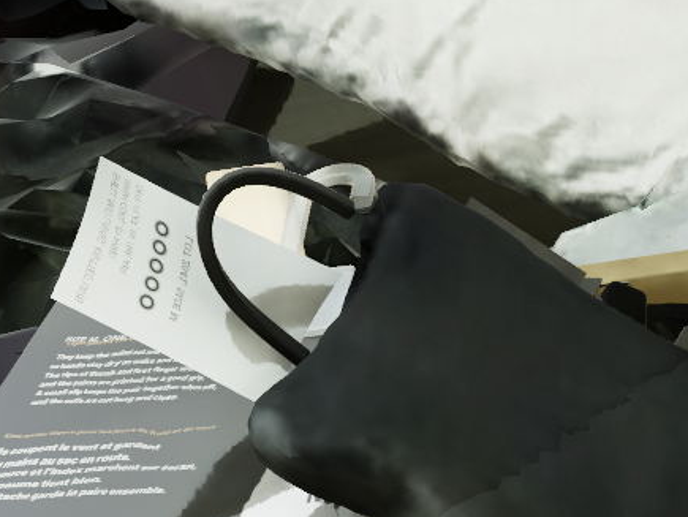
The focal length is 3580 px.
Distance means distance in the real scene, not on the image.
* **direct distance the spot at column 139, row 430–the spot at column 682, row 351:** 11 cm
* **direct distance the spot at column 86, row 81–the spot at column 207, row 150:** 15 cm
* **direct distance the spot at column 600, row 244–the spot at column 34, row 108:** 74 cm
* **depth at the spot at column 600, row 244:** 194 cm
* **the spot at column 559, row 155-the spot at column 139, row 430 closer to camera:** The spot at column 139, row 430
